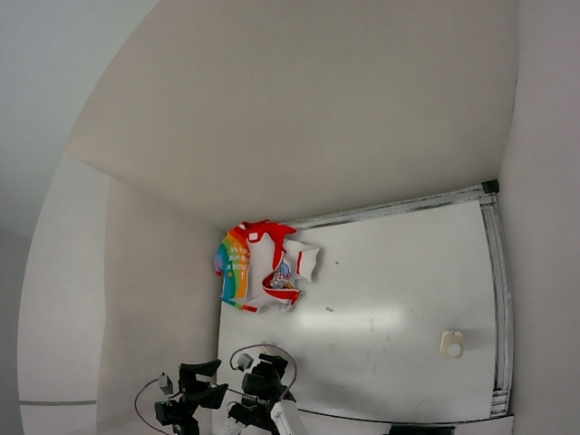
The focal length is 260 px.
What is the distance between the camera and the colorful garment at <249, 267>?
1099 mm
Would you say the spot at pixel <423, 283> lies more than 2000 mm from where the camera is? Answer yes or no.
no
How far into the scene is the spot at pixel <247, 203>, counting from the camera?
994 mm
